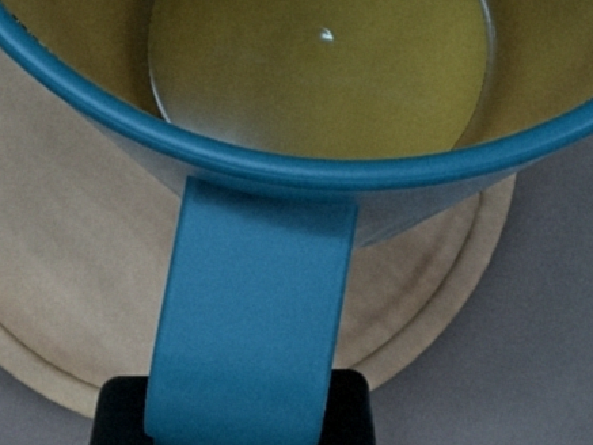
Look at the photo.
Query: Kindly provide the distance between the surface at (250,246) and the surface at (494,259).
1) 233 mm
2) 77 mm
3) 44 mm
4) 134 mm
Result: 4) 134 mm
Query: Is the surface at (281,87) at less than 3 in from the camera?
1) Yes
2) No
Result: 2) No
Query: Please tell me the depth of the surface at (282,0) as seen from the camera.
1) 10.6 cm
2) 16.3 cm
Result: 2) 16.3 cm
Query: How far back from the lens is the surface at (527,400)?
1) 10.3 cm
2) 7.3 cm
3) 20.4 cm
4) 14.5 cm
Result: 3) 20.4 cm
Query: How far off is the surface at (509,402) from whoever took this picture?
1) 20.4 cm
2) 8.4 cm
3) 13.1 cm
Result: 1) 20.4 cm
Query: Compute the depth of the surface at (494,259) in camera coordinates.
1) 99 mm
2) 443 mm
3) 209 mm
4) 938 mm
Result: 3) 209 mm
